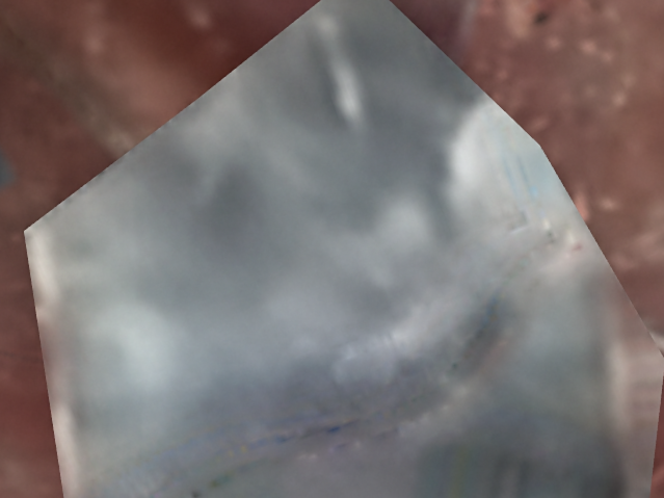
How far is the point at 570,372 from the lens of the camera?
165 mm

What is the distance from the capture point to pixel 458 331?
0.536 feet

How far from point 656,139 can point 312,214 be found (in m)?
0.071

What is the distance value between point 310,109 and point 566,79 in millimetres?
62

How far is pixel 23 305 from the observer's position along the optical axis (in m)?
0.208

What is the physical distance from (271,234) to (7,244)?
6.3cm

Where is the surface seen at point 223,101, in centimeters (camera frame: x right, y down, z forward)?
(-1.2, -1.7, 15.8)

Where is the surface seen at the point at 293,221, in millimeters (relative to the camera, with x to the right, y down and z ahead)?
(-5, -3, 161)

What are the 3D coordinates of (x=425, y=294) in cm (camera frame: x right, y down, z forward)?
(1.1, 0.5, 16.3)

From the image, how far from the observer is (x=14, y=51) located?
0.666 ft

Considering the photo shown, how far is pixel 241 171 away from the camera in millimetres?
159

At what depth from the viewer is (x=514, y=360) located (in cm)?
16.4

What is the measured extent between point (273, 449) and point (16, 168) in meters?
0.068

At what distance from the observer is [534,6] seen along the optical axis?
8.10 inches

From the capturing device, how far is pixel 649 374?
0.165 metres

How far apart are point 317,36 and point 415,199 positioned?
22 mm

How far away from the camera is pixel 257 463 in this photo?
164 millimetres
